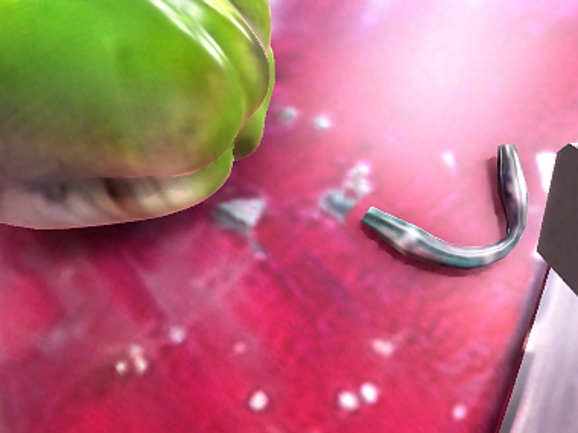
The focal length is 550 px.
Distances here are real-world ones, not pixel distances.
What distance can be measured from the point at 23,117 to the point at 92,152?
1.8 centimetres

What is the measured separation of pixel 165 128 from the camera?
0.133 meters

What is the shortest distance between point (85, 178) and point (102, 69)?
0.031 meters

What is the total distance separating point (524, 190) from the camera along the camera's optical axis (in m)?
0.179

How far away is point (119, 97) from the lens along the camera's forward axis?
127 millimetres

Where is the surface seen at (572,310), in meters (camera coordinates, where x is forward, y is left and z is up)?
(0.164, -0.080, -0.027)

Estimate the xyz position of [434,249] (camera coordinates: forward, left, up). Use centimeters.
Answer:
(16.9, -4.3, -1.0)

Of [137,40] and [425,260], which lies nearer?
[137,40]

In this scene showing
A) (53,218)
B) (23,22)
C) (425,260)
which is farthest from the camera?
(425,260)

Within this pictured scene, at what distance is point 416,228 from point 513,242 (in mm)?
30

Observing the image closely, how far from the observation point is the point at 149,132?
5.23 inches

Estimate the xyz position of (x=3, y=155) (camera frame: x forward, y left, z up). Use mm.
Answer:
(134, 71, 15)

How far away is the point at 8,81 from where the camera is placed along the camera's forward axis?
0.126 metres

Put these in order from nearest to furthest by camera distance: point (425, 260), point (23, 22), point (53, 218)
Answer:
1. point (23, 22)
2. point (53, 218)
3. point (425, 260)

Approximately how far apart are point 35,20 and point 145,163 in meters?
0.040

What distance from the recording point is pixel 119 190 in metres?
0.146

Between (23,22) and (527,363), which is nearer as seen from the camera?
(23,22)

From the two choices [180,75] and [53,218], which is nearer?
[180,75]

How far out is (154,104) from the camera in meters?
0.129

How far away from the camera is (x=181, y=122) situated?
0.435ft

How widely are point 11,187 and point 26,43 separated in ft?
0.128

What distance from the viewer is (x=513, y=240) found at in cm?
17.4

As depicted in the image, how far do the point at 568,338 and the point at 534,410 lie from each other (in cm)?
2.4
